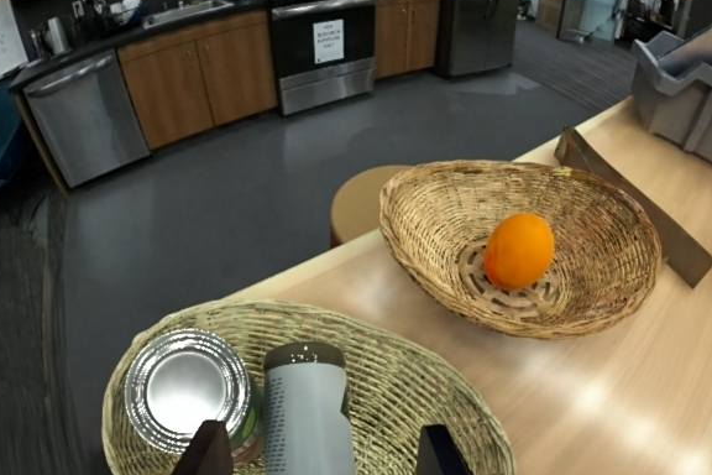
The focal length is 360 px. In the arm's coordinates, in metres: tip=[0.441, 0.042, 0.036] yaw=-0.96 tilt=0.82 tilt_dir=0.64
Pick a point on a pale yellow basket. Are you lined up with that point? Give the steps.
Pale yellow basket: pixel (414, 351)
Spot straight below the gripper: (333, 463)
Gap right in the image: about 0.045 m
Gap up in the image: about 0.064 m
Image right, in the arm's axes = (cos(yaw), sin(yaw)) = (cos(-0.96), sin(-0.96)) = (0.574, -0.819)
Image up, in the arm's axes = (-sin(yaw), cos(yaw)) = (0.819, 0.574)
Move = gap right * image right + gap up * image up = 0.045 * (0.574, -0.819) + 0.064 * (0.819, 0.574) = (0.078, 0.000) m
New position = tip + move = (0.441, 0.042) + (0.078, 0.000) = (0.519, 0.042) m
Distance to move = sqrt(0.078^2 + 0.000^2) = 0.078 m
Lined up (within 0.02 m)? 0.078 >= 0.02, so no
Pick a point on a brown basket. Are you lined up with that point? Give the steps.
Brown basket: pixel (408, 249)
Spot straight below the gripper: (333, 463)
Gap right in the image: about 0.052 m
Gap up in the image: about 0.144 m
Image right, in the arm's axes = (cos(yaw), sin(yaw)) = (cos(-0.96), sin(-0.96)) = (0.574, -0.819)
Image up, in the arm's axes = (-sin(yaw), cos(yaw)) = (0.819, 0.574)
Move = gap right * image right + gap up * image up = 0.052 * (0.574, -0.819) + 0.144 * (0.819, 0.574) = (0.148, 0.040) m
New position = tip + move = (0.441, 0.042) + (0.148, 0.040) = (0.589, 0.082) m
Distance to move = sqrt(0.148^2 + 0.040^2) = 0.153 m
Lined up (within 0.02 m)? 0.153 >= 0.02, so no
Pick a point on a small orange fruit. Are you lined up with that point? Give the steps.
Small orange fruit: pixel (527, 240)
Spot straight below the gripper: (333, 463)
Gap right in the image: about 0.140 m
Gap up in the image: about 0.137 m
Image right, in the arm's axes = (cos(yaw), sin(yaw)) = (cos(-0.96), sin(-0.96)) = (0.574, -0.819)
Image up, in the arm's axes = (-sin(yaw), cos(yaw)) = (0.819, 0.574)
Move = gap right * image right + gap up * image up = 0.140 * (0.574, -0.819) + 0.137 * (0.819, 0.574) = (0.193, -0.036) m
New position = tip + move = (0.441, 0.042) + (0.193, -0.036) = (0.634, 0.006) m
Distance to move = sqrt(0.193^2 + (-0.036)^2) = 0.196 m
Lined up (within 0.02 m)? 0.196 >= 0.02, so no
